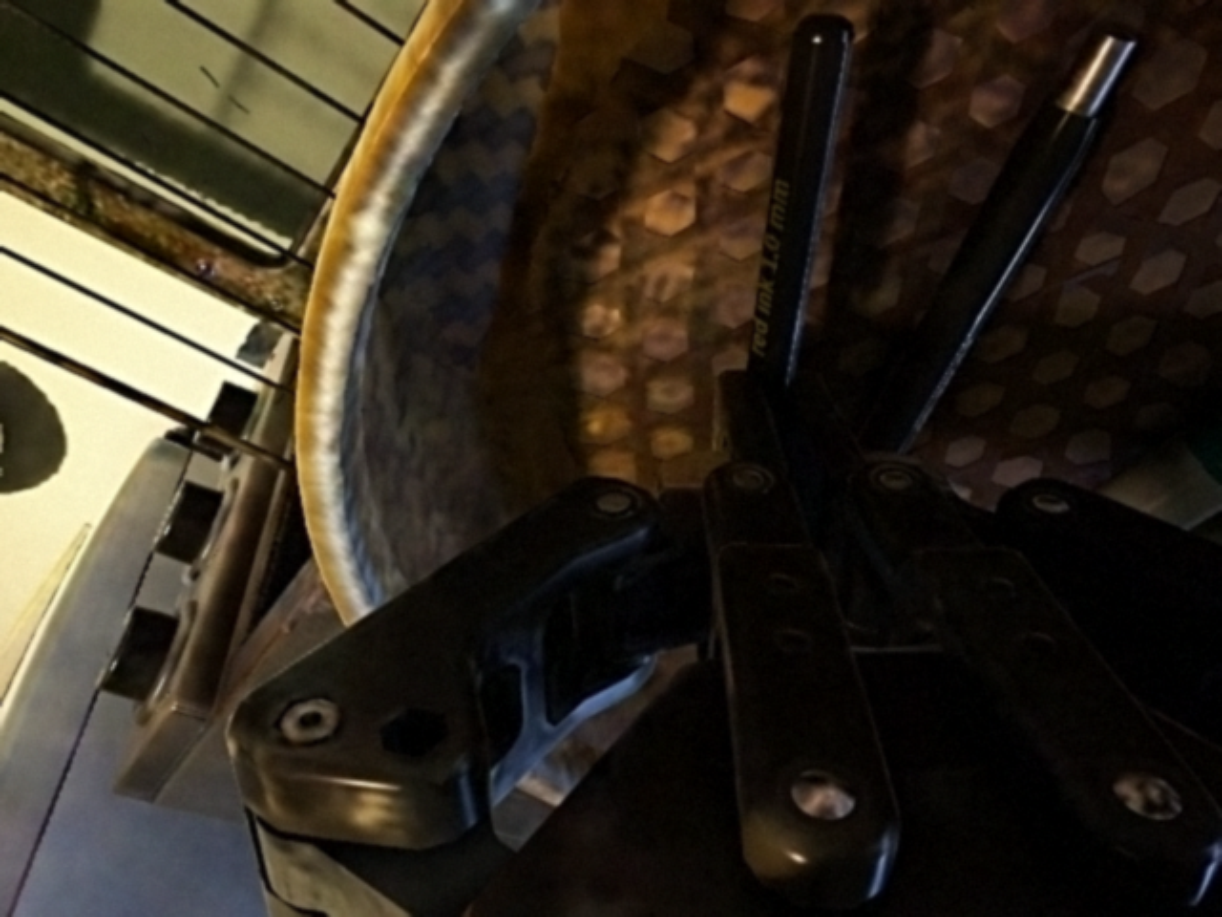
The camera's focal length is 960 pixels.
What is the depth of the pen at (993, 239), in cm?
15.7
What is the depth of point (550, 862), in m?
0.08
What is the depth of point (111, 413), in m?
0.54
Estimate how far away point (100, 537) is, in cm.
46.0
